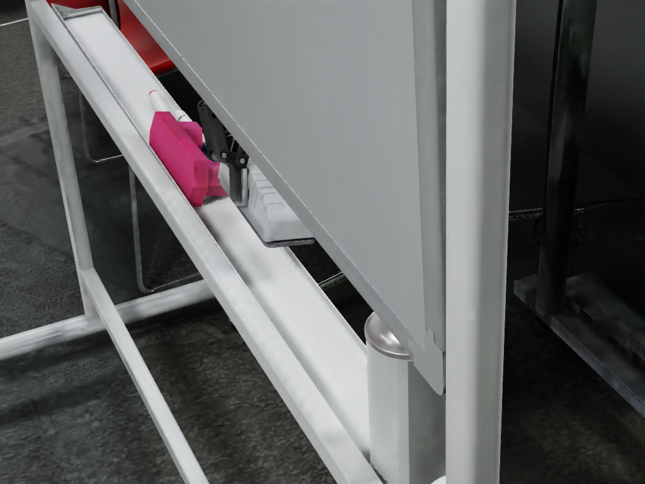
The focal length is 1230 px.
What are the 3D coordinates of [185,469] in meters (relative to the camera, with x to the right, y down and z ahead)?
(-0.183, 0.304, 1.640)

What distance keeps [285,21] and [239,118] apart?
0.632 ft

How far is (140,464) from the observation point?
195.8cm

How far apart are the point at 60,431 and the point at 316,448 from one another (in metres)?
1.128

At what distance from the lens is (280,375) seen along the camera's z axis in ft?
3.457

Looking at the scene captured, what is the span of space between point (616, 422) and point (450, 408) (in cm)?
134.4

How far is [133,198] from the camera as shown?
222.8cm

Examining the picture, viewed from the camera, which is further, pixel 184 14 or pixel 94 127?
pixel 94 127

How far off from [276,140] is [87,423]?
1237mm

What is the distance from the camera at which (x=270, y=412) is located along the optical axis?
204.1 cm

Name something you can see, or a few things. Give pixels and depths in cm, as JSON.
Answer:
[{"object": "chair", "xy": [85, 151], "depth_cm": 275.3}]

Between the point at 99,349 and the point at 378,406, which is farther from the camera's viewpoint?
the point at 99,349

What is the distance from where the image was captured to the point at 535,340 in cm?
215.5

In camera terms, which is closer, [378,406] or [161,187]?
[378,406]

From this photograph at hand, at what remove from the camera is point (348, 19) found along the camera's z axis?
2.344ft

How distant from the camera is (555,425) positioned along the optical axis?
77.72 inches

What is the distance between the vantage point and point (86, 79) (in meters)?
1.557

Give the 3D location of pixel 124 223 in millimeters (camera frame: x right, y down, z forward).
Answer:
(-413, -39, 2559)
